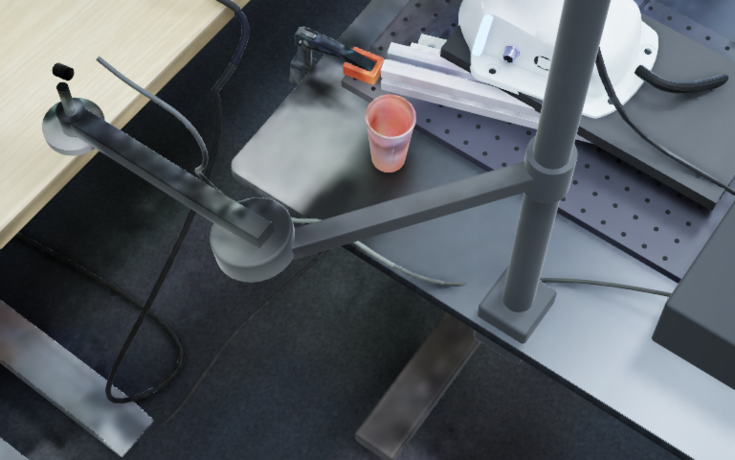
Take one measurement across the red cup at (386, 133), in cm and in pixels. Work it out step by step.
True span ≈ 4.6 cm
Opposite edges: (368, 133), (411, 133)
Span in the image = 411 − 368 = 43 px
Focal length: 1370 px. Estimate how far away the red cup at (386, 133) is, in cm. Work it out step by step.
Depth = focal length × true span ÷ span in the image = 1370 × 4.6 ÷ 43 = 146.6 cm
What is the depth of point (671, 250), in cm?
146.1
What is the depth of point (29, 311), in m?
2.240
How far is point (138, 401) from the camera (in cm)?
216.7
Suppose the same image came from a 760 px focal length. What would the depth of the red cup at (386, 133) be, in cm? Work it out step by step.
Depth = focal length × true span ÷ span in the image = 760 × 4.6 ÷ 43 = 81.3 cm
